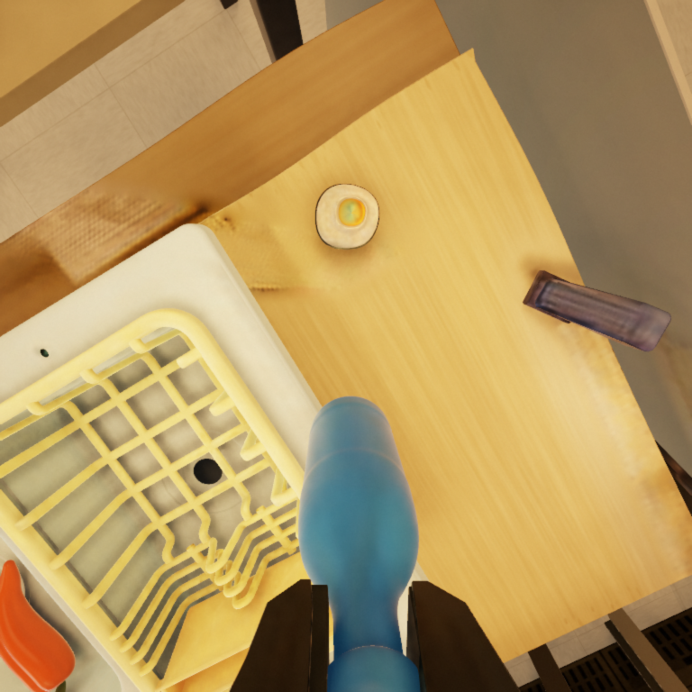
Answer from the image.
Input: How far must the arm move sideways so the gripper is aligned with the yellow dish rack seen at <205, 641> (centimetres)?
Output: Estimate: 7.8cm left.
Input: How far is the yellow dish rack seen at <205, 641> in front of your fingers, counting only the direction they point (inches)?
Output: Still 4.6in.
